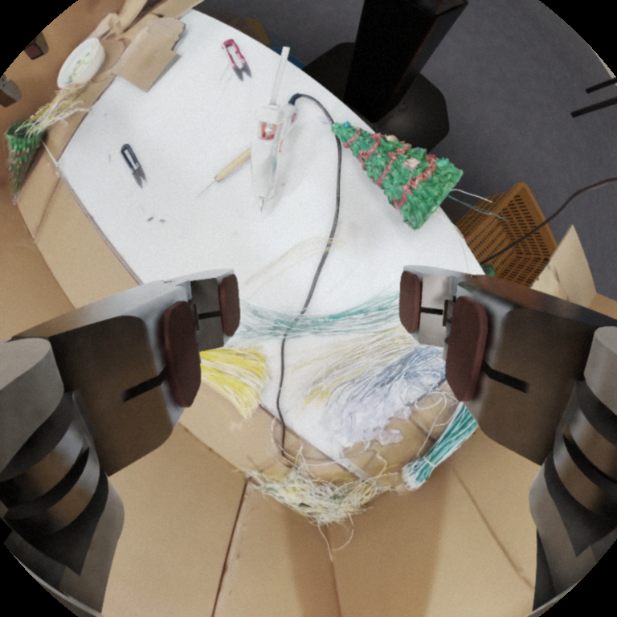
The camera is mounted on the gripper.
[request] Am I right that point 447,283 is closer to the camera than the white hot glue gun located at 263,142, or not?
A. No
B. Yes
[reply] B. Yes
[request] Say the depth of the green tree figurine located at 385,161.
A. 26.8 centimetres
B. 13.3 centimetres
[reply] A. 26.8 centimetres
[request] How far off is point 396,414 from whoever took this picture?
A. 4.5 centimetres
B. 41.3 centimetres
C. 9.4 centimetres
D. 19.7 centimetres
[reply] B. 41.3 centimetres
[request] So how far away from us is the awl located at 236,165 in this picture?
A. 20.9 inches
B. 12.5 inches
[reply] B. 12.5 inches
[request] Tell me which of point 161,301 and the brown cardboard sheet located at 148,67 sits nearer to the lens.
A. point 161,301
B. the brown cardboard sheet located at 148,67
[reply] A. point 161,301
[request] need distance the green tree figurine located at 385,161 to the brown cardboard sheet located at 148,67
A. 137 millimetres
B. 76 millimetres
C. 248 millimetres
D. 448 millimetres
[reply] D. 448 millimetres
